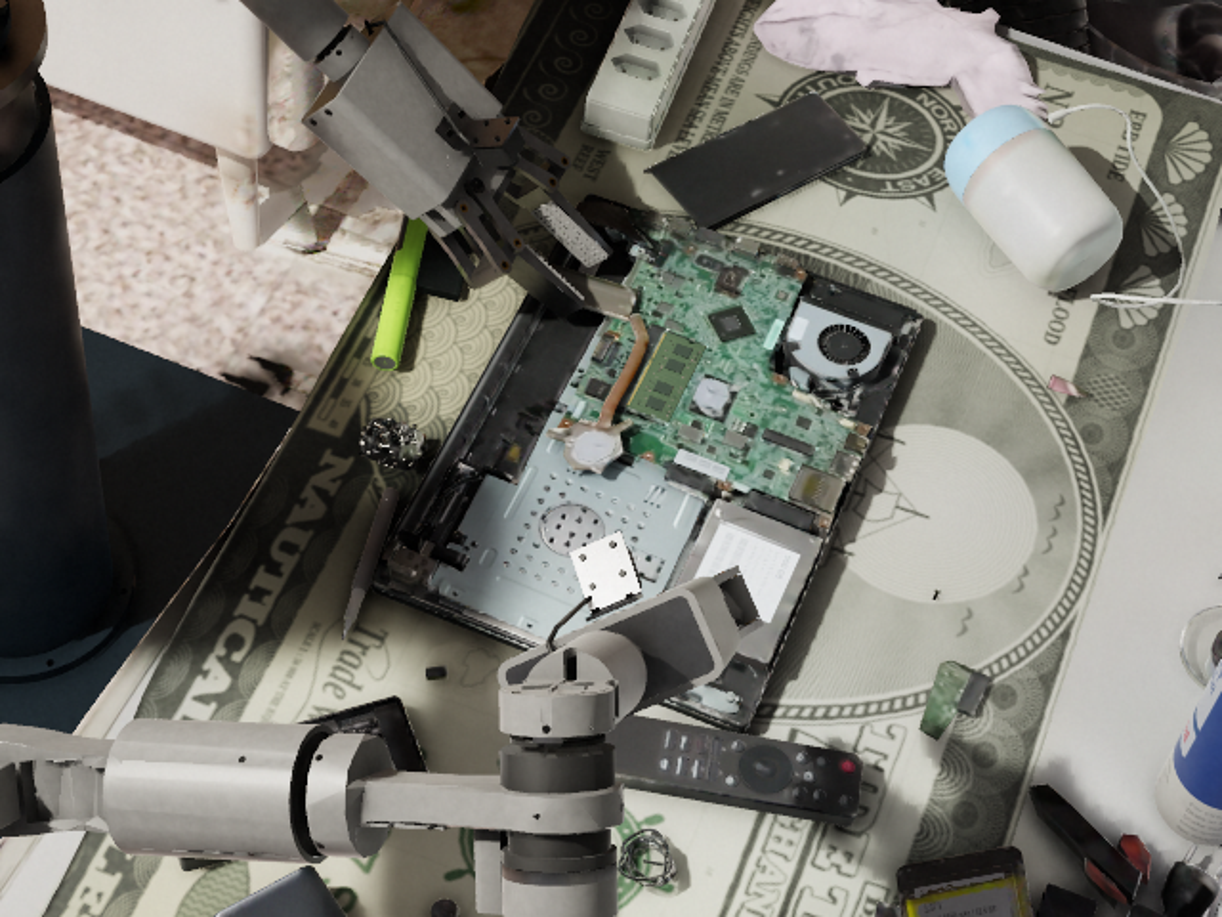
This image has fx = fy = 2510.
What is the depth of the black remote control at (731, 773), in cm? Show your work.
Actual size: about 4.3 cm
Edge pixels: (726, 805), (738, 733)
Size in pixels = sqrt((738 - 726)^2 + (805 - 733)^2) = 73 px
Depth = focal length * actual size / size in pixels = 2510 * 4.3 / 73 = 147.8 cm
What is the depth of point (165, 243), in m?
2.623
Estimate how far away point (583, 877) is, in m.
0.978
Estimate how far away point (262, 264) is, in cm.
261.7
